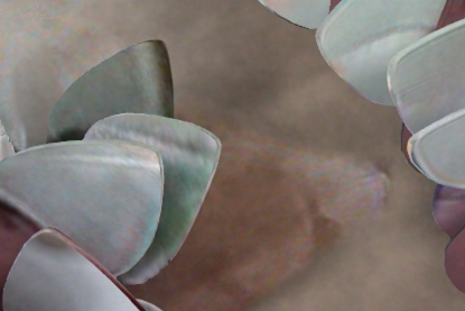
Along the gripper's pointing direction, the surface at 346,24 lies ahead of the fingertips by 20.9 centimeters.
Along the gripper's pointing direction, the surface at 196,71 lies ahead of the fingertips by 32.0 centimeters.
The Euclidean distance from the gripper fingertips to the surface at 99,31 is 39.2 centimeters.
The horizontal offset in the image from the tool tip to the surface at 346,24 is 1.8 centimeters right.
